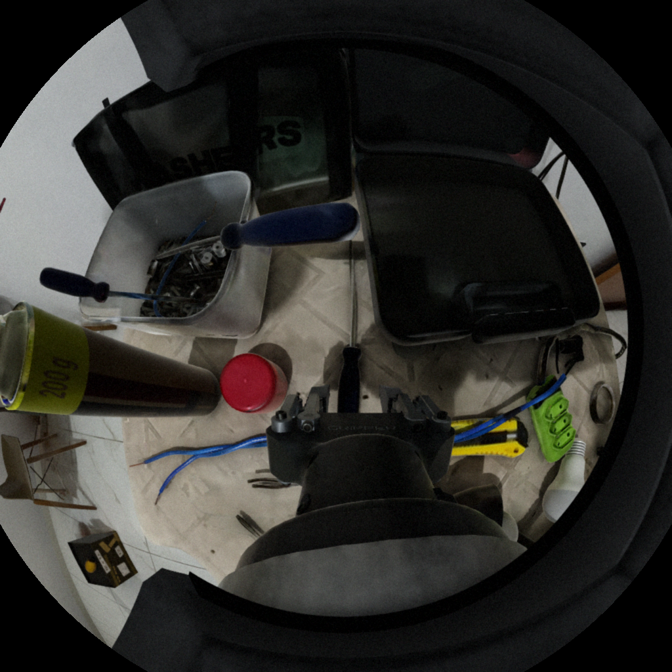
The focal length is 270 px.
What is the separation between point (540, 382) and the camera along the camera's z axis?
23.4 centimetres

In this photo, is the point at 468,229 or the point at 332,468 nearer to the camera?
the point at 332,468

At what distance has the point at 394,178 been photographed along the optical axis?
0.317m

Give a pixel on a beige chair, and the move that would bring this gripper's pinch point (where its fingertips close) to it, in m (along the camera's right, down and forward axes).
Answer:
(72,447), offset (-1.431, 0.552, 0.590)

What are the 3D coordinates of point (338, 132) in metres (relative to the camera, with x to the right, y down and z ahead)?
(0.003, -0.212, 0.220)

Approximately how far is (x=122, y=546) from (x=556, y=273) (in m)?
2.000

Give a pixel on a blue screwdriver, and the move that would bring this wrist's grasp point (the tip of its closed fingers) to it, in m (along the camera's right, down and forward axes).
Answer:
[352,380], offset (-0.001, -0.005, 0.004)

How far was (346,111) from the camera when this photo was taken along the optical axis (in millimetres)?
197

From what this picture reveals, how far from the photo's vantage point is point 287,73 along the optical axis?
14.2 cm

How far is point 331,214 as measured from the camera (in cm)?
11.1

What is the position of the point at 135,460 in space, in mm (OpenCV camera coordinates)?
(-251, 156, 240)

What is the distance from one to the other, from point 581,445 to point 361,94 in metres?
0.507

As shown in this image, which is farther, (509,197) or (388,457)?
(509,197)

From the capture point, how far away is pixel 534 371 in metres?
0.252

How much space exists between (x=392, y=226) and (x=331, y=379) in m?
0.194

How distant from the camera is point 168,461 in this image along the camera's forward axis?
0.241 metres

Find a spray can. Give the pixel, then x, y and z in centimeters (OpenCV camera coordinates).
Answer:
[36,358], at (-12.9, 1.0, 6.1)

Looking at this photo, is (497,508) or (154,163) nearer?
(497,508)

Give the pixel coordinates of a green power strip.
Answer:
(552,431)

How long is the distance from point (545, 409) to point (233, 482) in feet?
1.135

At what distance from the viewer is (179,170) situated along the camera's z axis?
7.93 inches
